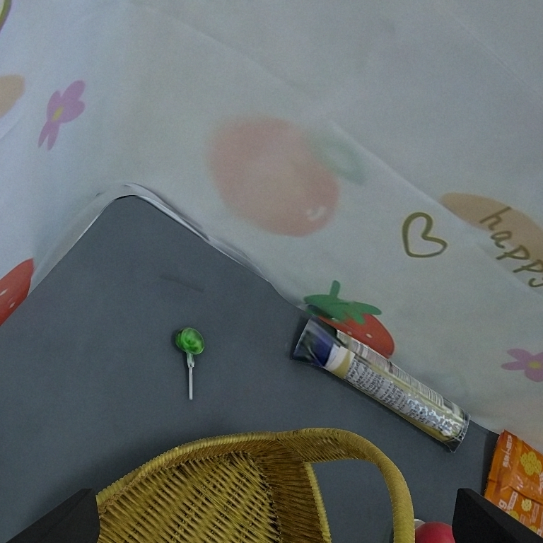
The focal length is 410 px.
- the wrapped biscuit roll at [378, 384] depth value: 553 millimeters
- the green lollipop at [192, 339] depth value: 477 millimeters
- the spot at [310, 429] depth value: 373 millimeters
- the spot at [506, 522] depth value: 84 millimeters
- the spot at [261, 274] depth value: 587 millimeters
